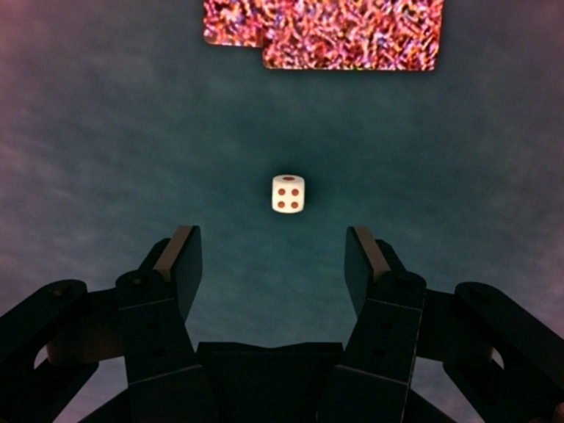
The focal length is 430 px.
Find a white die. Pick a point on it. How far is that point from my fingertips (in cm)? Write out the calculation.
Where the fingertips would meet: at (273, 253), depth ≈ 15.7 cm
White die: at (283, 200), depth ≈ 22.6 cm
Ahead = object depth - fingertip depth = 22.6 - 15.7 = 6.9 cm
Right of the fingertips ≈ 0.4 cm
Down from the fingertips ≈ -2.1 cm
Distance = sqrt(ahead^2 + right^2 + down^2) = sqrt(6.9^2 + 0.4^2 + (-2.1)^2) = 7.2 cm
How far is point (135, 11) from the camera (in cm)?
21.0
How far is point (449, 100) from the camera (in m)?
0.224
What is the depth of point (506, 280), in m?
0.262
